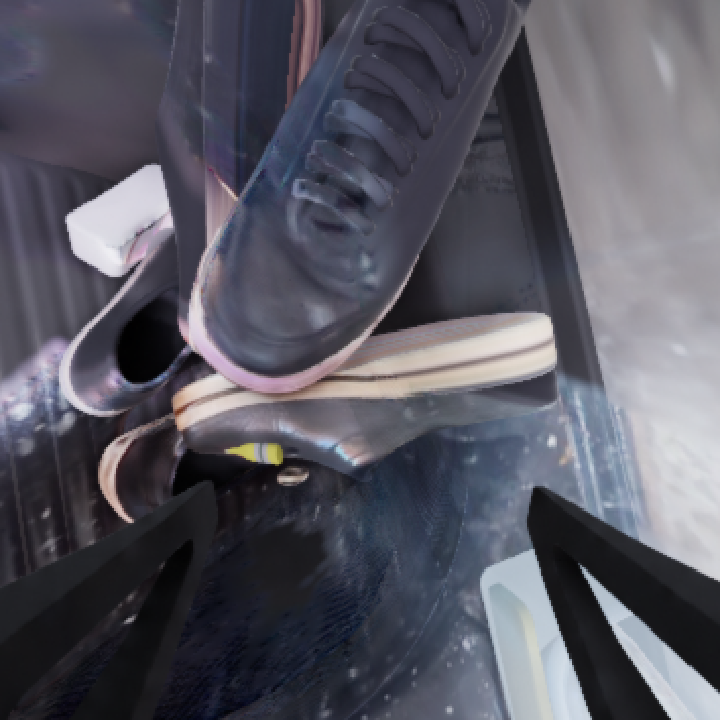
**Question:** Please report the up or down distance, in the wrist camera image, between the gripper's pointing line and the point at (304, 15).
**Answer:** 17.7 cm up.

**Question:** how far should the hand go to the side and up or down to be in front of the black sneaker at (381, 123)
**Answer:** The offset is 0.3 cm to the right and 11.0 cm up.

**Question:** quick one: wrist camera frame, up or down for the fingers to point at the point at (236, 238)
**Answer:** Up from the camera's view.

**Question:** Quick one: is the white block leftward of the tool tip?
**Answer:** yes

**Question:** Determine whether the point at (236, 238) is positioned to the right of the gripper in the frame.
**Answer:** no

